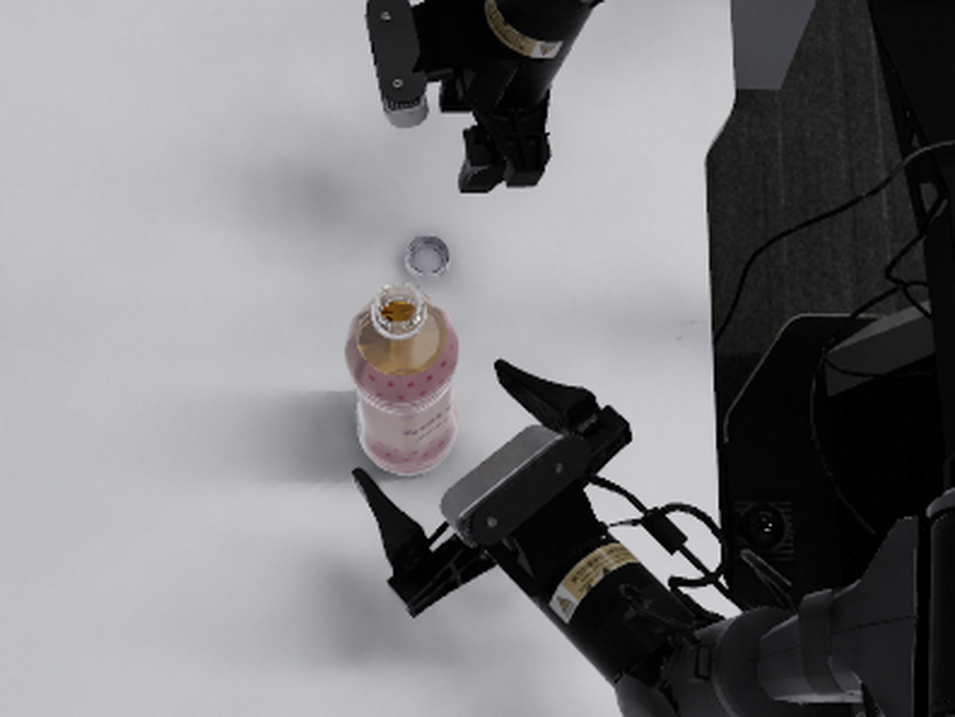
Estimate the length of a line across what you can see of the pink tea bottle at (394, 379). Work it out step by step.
Actual size ≈ 5.7 cm
Edges: (352, 379), (453, 379)
Size in the image = 453 - 352 = 101 px
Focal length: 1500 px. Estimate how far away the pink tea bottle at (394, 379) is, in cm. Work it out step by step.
Depth = focal length * actual size / size in the image = 1500 * 5.7 / 101 = 84.7 cm
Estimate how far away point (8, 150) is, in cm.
106.1
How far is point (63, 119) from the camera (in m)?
1.076
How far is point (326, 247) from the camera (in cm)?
105.4
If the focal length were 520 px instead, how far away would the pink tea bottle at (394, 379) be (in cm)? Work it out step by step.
Depth = focal length * actual size / size in the image = 520 * 5.7 / 101 = 29.3 cm
